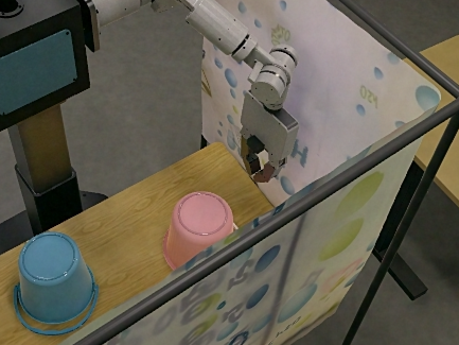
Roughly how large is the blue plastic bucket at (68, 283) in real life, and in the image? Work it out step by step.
True size ≈ 26.3 cm
Edge pixels: (56, 232), (56, 335)
Apparent size = 335 - 232 = 103 px
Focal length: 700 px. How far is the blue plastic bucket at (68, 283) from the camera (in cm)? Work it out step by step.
Distance from the camera = focal length * true size / apparent size = 700 * 26.3 / 103 = 178.7 cm
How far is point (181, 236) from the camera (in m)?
1.81
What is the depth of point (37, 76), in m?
1.68
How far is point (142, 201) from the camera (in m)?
2.07
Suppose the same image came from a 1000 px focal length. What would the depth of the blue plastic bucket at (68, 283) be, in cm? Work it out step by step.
Distance from the camera = focal length * true size / apparent size = 1000 * 26.3 / 103 = 255.3 cm
